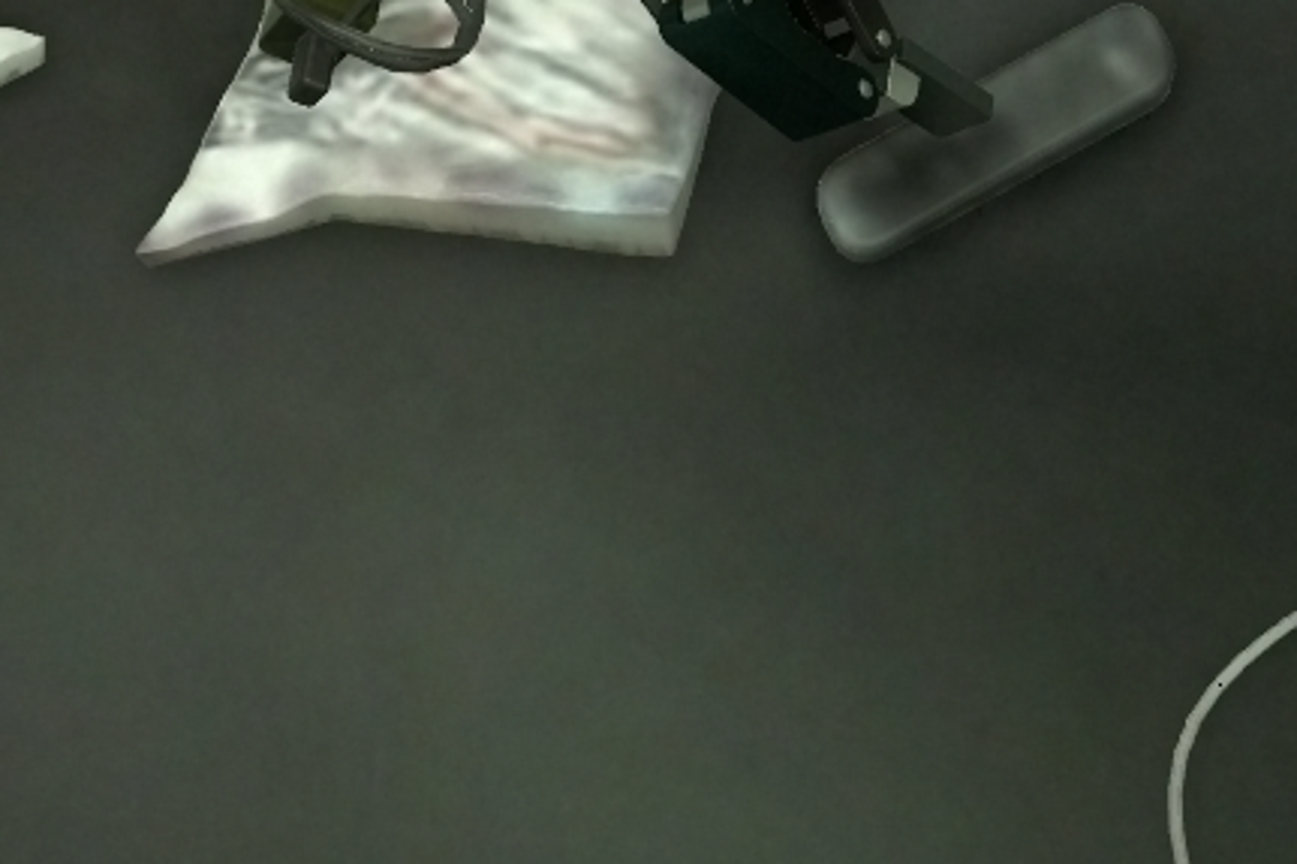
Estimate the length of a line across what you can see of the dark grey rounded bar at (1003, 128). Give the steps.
Actual size ≈ 11.6 cm
Opposite edges: (824, 227), (1167, 39)
Size in pixels = √((1167 − 824)² + (227 − 39)²) = 391 px
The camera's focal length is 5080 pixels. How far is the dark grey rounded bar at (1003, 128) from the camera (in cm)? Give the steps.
Depth = focal length × actual size ÷ size in pixels = 5080 × 11.6 ÷ 391 = 150.7 cm
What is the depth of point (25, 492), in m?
1.440
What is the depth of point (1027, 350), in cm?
144.7
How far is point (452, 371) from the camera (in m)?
1.452
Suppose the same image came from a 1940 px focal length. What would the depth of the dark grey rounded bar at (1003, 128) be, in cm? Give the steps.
Depth = focal length × actual size ÷ size in pixels = 1940 × 11.6 ÷ 391 = 57.6 cm
